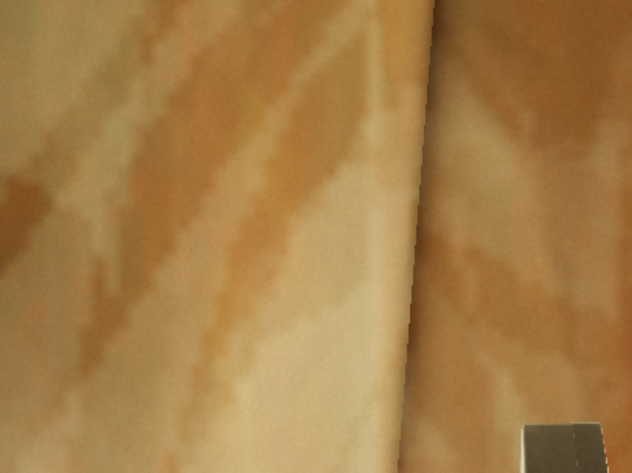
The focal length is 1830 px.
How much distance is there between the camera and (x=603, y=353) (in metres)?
0.237

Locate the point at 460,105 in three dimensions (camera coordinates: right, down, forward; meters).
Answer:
(0.019, -0.017, 0.236)

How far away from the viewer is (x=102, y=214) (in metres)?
0.156

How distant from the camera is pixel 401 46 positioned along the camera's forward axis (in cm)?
22.6

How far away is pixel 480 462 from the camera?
0.246 m

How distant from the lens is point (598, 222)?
235mm

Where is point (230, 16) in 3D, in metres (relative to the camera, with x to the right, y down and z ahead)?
(-0.008, -0.021, 0.176)

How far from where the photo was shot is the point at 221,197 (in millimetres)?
182

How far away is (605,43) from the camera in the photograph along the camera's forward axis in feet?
0.758

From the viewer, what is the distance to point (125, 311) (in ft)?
0.536

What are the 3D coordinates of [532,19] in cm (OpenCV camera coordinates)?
(2.8, -2.8, 23.2)

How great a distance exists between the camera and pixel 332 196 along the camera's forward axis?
0.698ft
